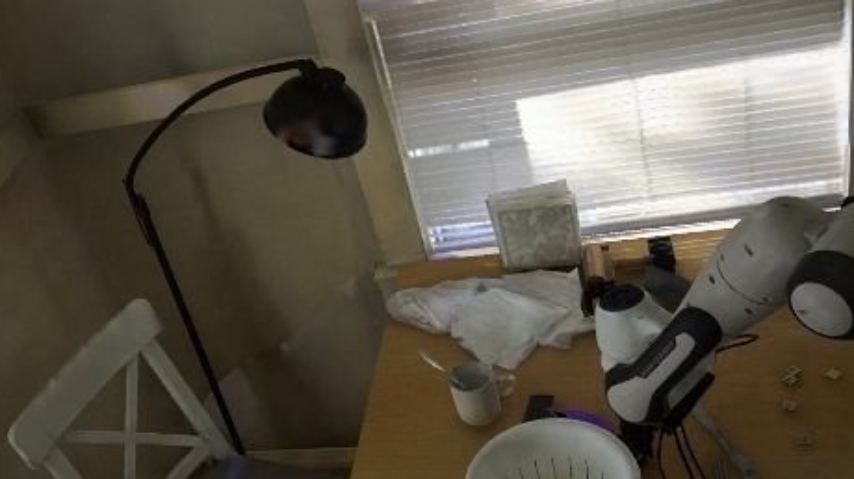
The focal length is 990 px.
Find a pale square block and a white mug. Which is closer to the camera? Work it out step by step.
Pale square block: pixel (544, 247), depth ≈ 213.1 cm
White mug: pixel (468, 407), depth ≈ 180.0 cm
Comparison: 180.0 < 213.1
Closer to the camera: white mug
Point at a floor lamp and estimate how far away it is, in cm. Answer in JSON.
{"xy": [309, 104], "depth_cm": 180.7}
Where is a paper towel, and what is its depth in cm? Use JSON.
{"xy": [492, 312], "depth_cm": 202.7}
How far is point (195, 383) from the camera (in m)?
2.801
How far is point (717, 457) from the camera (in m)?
1.611
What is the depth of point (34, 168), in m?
2.338
